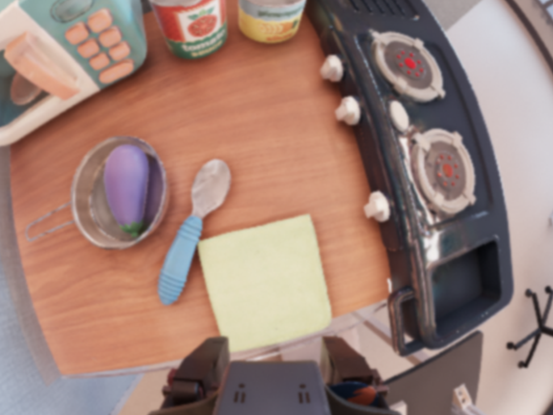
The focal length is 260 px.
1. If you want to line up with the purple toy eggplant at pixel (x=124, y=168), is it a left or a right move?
left
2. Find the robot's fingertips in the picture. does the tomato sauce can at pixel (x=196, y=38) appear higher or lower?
higher
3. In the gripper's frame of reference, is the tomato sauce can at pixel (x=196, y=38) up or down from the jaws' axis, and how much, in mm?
240 millimetres up
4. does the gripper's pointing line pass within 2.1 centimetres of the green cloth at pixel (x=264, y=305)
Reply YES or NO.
YES
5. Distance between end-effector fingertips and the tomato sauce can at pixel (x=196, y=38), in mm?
261 millimetres
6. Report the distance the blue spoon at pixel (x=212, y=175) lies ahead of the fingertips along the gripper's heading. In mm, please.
93 millimetres
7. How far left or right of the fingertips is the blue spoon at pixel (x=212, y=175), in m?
0.054 metres to the left
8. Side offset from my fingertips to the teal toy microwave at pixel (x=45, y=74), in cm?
18.6 centimetres to the left
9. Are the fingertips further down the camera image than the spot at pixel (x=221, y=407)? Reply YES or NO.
NO
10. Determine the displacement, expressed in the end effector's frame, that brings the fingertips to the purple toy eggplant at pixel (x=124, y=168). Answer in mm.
118 millimetres to the left, 114 millimetres up and 52 millimetres forward
